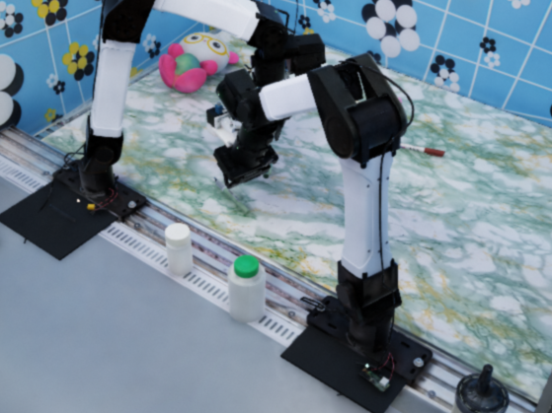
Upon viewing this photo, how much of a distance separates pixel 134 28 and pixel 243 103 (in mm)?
222

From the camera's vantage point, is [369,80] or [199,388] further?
[199,388]

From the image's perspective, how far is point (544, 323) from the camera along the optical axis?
1.246m

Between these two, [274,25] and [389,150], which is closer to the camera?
[389,150]

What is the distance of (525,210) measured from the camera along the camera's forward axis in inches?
57.47

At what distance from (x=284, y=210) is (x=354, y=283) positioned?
361 millimetres

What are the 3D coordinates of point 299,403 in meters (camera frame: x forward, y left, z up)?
(1.119, -0.035, -0.290)

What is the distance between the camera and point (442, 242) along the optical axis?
138.7 centimetres

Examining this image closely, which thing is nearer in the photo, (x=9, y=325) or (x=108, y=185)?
(x=9, y=325)

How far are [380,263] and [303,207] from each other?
373mm

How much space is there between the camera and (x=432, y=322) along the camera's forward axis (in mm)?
1243

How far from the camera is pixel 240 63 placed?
185.8 centimetres

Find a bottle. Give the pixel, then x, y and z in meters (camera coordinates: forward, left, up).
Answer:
(239, 297), at (1.193, 0.057, -0.142)

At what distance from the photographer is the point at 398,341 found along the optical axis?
119.6 cm

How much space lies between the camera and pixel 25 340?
119.8 cm

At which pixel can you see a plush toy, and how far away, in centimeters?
(186,58), 174.4 centimeters

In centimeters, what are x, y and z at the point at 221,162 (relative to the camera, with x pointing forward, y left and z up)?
(132.4, 9.5, 7.7)

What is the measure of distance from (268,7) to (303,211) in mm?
383

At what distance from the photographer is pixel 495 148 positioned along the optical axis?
5.284ft
